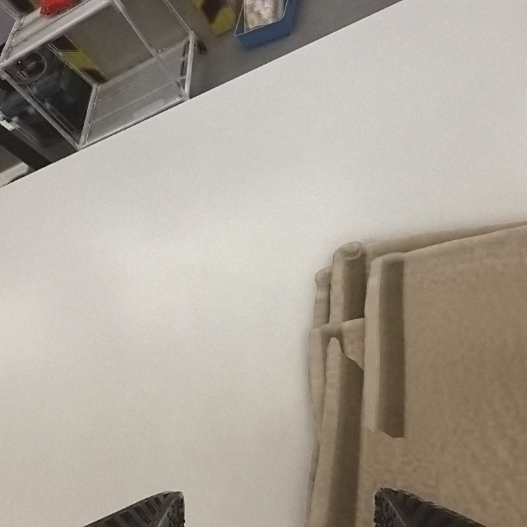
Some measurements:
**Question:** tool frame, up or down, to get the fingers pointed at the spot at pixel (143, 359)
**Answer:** Down

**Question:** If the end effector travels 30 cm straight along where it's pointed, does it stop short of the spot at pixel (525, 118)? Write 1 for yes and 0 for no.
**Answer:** 0

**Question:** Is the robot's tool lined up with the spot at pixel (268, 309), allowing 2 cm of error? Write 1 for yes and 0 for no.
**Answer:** 1

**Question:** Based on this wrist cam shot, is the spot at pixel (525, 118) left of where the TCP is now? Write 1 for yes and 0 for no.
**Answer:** 0

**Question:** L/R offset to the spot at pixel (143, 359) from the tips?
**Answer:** Left by 7.8 cm

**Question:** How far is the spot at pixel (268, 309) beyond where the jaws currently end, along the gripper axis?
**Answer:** 15.0 cm

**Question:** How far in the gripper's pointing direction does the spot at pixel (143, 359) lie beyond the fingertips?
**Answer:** 17.2 cm

